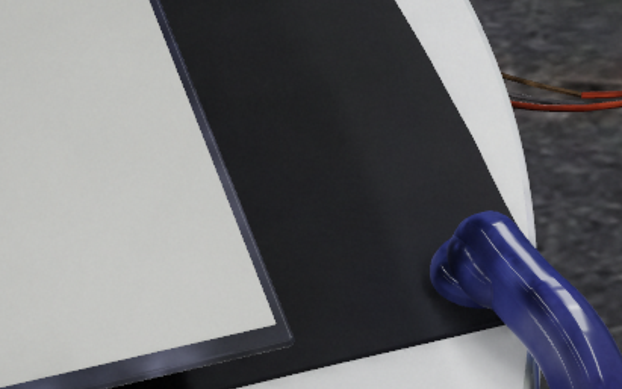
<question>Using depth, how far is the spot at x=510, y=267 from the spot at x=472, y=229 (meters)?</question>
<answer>0.023</answer>
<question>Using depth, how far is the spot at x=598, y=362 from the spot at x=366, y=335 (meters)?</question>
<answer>0.077</answer>
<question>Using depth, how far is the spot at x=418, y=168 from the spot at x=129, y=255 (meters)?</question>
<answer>0.134</answer>
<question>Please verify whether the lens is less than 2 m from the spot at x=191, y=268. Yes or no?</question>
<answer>Yes.</answer>
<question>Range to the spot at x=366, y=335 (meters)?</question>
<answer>0.954</answer>
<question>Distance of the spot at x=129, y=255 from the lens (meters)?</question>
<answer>0.922</answer>
